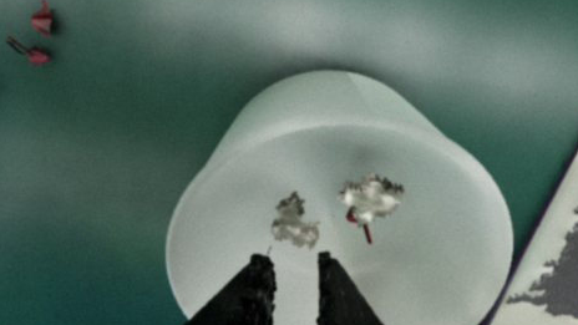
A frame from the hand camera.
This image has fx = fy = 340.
I want to know how far the crumpled scraps at pixel x=365, y=196 is from the camera. Report lengths in cm. Use a full sentence.
=> The z-distance from the camera to the crumpled scraps at pixel x=365, y=196 is 10.1 centimetres.
Find the distance between the spot at x=249, y=208 and the camera. Report lengths in cm. Use a full sentence.
=> From where the picture was taken, the spot at x=249, y=208 is about 10.9 centimetres away.
What's the camera depth reading for the spot at x=465, y=69? Report lengths in cm. Use a full sentence.
=> As far as I can tell, the spot at x=465, y=69 is 12.2 centimetres from the camera.
does the spot at x=412, y=273 sit further than 7.9 centimetres away from the lens
True or false?
=> True.
Distance of the crumpled scraps at pixel x=365, y=196 relative to the spot at x=406, y=233? Report lengths in cm. Use a full sentence.
=> The direct distance between the spot at x=406, y=233 and the crumpled scraps at pixel x=365, y=196 works out to 2.3 centimetres.
I'm trying to figure out if the spot at x=116, y=168 or the spot at x=451, y=143 is closer to the camera. Which? Use a full sentence.
=> For the spot at x=116, y=168 versus the spot at x=451, y=143, closer to the camera is the spot at x=451, y=143.
